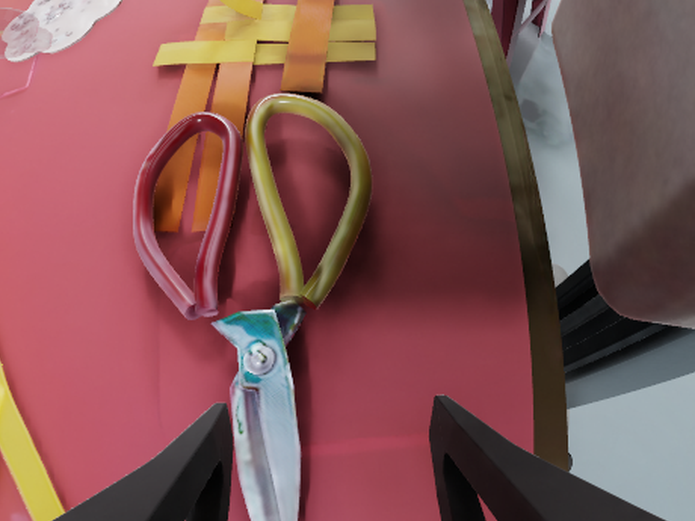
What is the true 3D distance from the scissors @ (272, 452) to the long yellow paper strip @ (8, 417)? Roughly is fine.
~13cm

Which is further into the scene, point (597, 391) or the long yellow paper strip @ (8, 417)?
point (597, 391)

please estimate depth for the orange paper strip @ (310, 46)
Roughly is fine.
~25cm

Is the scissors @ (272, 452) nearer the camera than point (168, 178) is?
yes

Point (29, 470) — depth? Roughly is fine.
~16cm

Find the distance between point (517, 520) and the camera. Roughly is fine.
~6cm

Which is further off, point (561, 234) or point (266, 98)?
point (561, 234)

